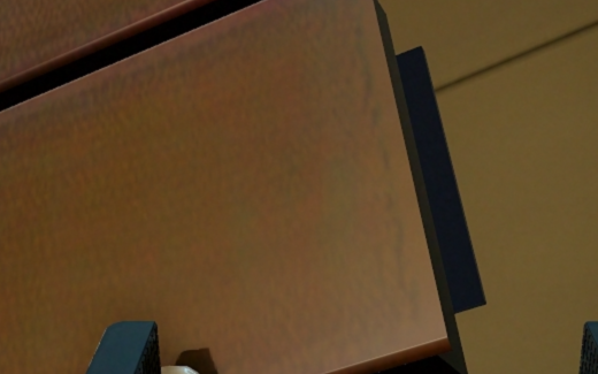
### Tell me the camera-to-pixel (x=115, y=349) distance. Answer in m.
0.150

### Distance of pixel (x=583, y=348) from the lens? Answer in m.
0.155

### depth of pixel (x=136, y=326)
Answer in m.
0.156

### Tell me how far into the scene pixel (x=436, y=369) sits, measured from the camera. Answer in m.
0.156

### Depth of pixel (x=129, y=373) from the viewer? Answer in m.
0.143

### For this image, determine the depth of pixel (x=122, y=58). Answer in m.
0.216

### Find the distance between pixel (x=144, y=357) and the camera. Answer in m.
0.148

